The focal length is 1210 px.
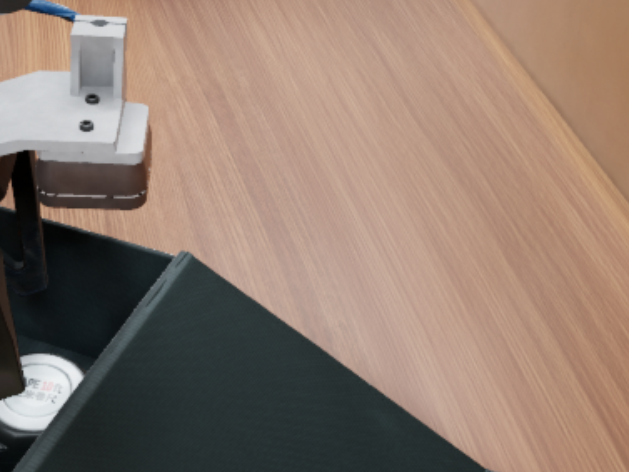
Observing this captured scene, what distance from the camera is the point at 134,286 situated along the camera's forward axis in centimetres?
58.1

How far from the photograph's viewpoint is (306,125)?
0.837 meters

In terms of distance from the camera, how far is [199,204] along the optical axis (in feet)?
2.445

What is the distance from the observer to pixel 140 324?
1.707 ft

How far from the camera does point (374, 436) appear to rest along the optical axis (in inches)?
21.74

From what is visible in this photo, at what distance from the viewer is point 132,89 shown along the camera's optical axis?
856 millimetres

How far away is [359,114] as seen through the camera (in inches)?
33.74

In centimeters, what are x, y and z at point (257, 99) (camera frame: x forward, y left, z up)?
(86.1, 4.0, 9.7)

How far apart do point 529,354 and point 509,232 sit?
0.380 ft

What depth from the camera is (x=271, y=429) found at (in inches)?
20.52

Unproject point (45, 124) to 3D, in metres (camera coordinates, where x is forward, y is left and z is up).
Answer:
(0.449, 0.100, 0.042)

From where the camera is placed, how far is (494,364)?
64.8 cm

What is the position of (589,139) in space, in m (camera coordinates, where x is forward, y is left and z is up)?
(0.842, -0.188, 0.066)

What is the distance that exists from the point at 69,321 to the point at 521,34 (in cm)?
47.8

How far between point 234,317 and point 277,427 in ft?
0.193

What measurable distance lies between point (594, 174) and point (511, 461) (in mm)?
290

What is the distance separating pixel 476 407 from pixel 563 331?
0.088m
